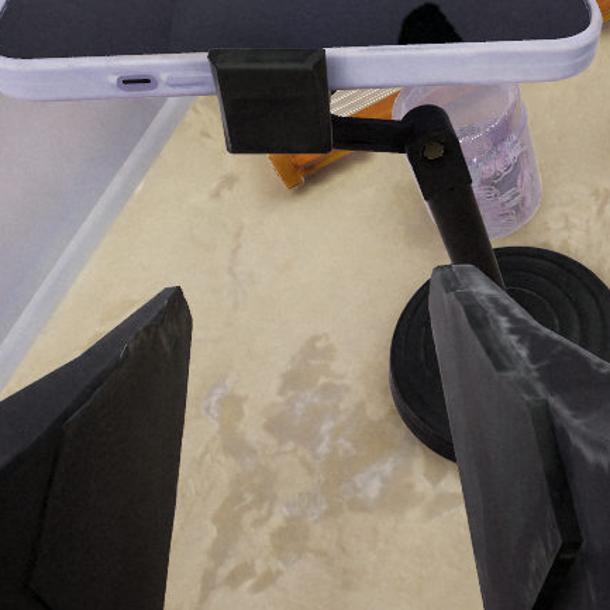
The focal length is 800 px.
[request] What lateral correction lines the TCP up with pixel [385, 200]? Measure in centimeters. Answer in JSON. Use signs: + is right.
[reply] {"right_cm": 2.0}
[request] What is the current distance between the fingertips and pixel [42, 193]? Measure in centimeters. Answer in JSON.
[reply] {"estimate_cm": 44.3}
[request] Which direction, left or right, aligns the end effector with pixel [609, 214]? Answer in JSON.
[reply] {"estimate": "right"}
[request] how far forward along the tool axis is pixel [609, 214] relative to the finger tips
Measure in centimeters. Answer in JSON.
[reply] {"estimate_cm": 16.2}
